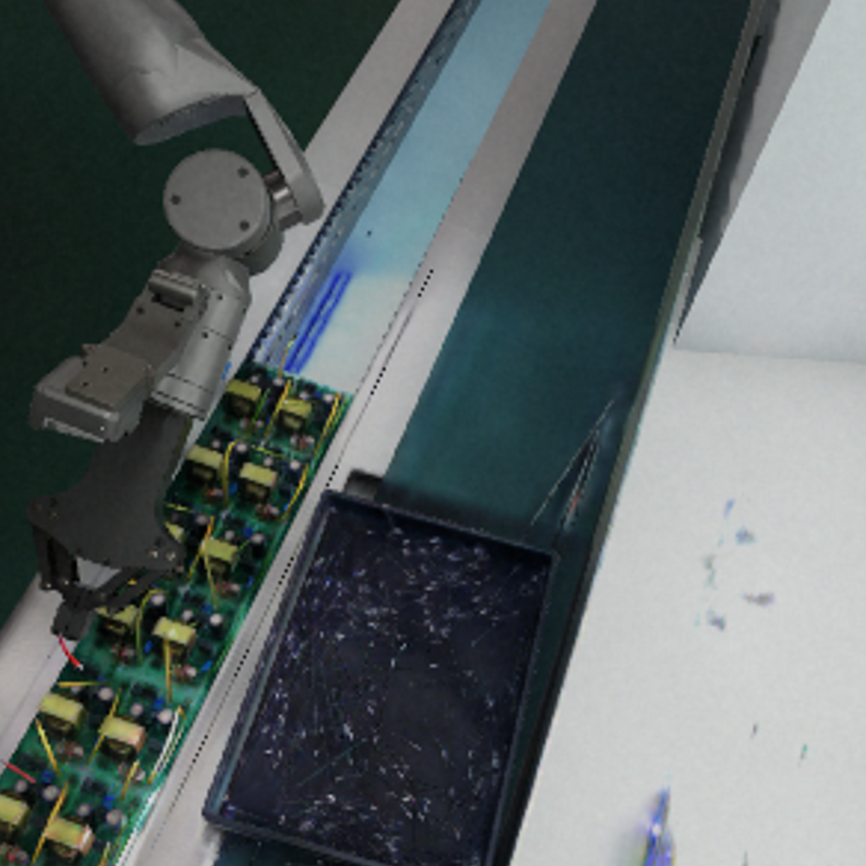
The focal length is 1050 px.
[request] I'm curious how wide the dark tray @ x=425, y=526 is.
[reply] Roughly 169 millimetres.
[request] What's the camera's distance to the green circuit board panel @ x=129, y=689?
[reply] Roughly 680 millimetres.
